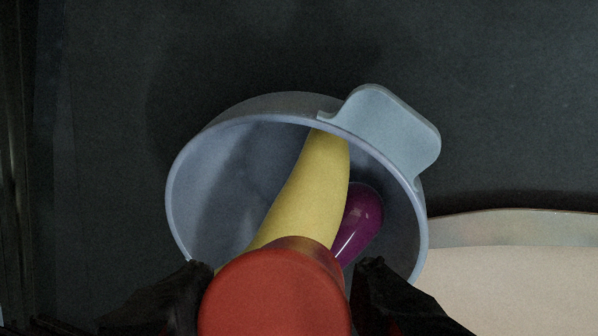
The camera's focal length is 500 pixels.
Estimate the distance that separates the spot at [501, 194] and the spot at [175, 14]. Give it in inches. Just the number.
7.1
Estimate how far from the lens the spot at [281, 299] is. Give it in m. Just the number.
0.100
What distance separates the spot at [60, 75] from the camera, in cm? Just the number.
27.3
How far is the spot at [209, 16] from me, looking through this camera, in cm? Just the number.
23.1
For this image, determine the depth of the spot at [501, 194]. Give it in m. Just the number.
0.245
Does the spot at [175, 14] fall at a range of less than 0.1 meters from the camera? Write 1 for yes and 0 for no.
0
